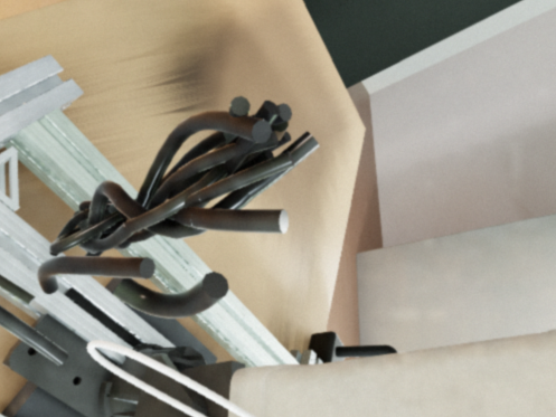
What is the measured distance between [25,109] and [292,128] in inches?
20.64

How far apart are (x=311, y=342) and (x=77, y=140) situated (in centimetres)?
45.3

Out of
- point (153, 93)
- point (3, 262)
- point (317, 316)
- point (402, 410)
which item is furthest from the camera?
point (317, 316)

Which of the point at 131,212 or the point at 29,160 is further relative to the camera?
the point at 29,160

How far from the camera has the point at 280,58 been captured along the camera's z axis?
29.84 inches

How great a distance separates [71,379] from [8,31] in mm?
306

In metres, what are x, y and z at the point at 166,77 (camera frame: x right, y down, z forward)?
(-0.151, -0.175, 0.449)

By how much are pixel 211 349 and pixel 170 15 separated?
465mm

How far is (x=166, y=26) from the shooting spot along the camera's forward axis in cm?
47.5

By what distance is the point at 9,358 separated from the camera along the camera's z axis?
0.22m

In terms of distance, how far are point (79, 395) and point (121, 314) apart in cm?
6.2

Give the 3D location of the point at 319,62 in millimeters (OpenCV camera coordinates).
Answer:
(114, -416, 966)

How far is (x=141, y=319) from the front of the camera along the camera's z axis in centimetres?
29.4

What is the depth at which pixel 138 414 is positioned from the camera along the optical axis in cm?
21.0

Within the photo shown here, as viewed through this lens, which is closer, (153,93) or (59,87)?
(59,87)

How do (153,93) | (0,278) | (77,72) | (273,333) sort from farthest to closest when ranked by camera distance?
1. (273,333)
2. (153,93)
3. (77,72)
4. (0,278)

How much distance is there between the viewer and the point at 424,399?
14.0 centimetres

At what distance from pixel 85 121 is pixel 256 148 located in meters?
0.29

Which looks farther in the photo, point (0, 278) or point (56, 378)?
point (56, 378)

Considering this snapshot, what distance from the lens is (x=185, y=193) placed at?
0.463ft

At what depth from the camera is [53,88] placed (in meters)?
0.28

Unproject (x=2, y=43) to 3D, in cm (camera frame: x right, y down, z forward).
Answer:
(-24.5, -14.7, 29.3)

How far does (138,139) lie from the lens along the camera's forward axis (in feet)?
1.27
